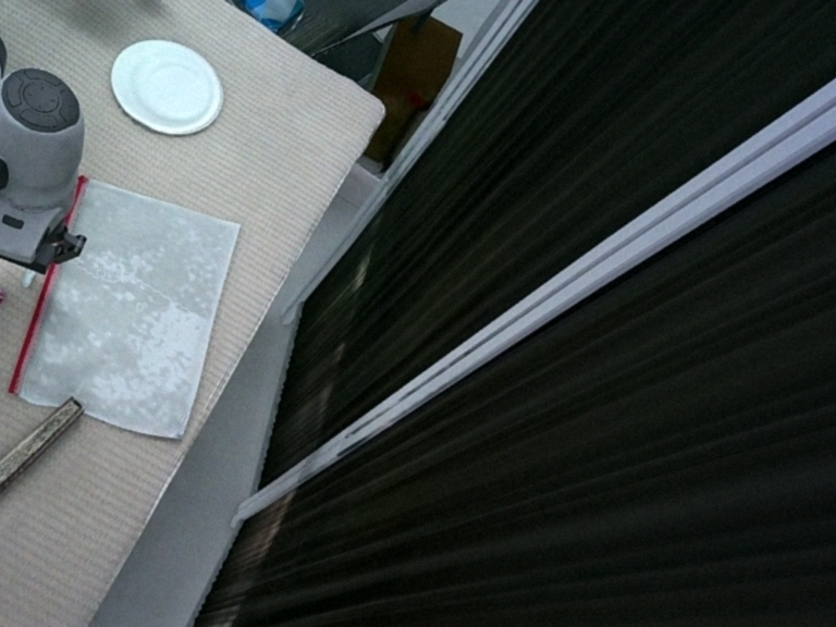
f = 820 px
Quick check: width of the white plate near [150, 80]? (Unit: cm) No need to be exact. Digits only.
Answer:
17
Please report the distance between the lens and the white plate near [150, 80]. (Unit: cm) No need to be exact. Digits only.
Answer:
126
